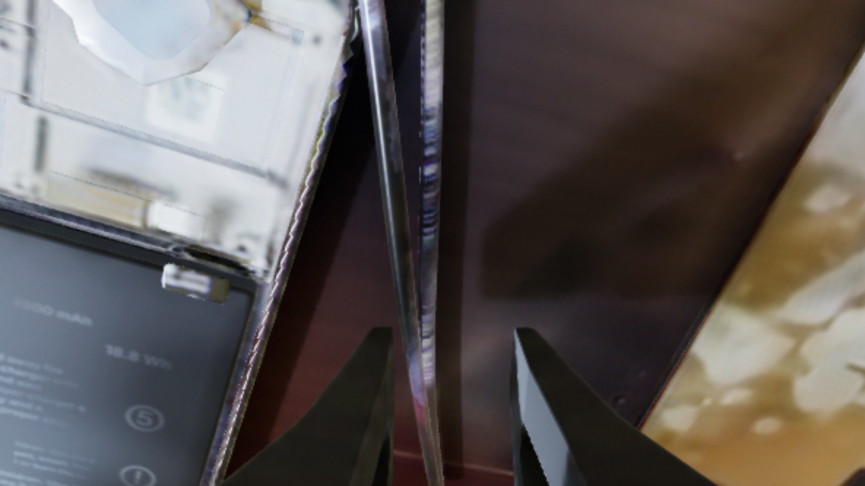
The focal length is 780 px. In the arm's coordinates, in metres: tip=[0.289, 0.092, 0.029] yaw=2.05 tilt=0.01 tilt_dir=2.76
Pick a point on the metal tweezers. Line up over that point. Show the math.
Metal tweezers: pixel (418, 342)
Going straight down, the gripper lands at: (449, 302)
Error right in the picture ≈ -0.006 m
Error up in the picture ≈ -0.003 m
Picture right, in the arm's axes = (cos(yaw), sin(yaw)) = (cos(2.05), sin(2.05)) = (-0.461, 0.887)
Picture up, in the arm's axes = (-sin(yaw), cos(yaw)) = (-0.887, -0.461)
Move = error right × picture right + error up × picture up = -0.006 × (-0.461, 0.887) + (-0.003) × (-0.887, -0.461) = (0.005, -0.004) m
Goal = tip + move = (0.289, 0.092) + (0.005, -0.004) = (0.294, 0.088) m
Length of the move = √(0.005² + (-0.004)²) = 0.006 m
Lined up before the move (within 0.02 m)? 0.006 < 0.02, so yes
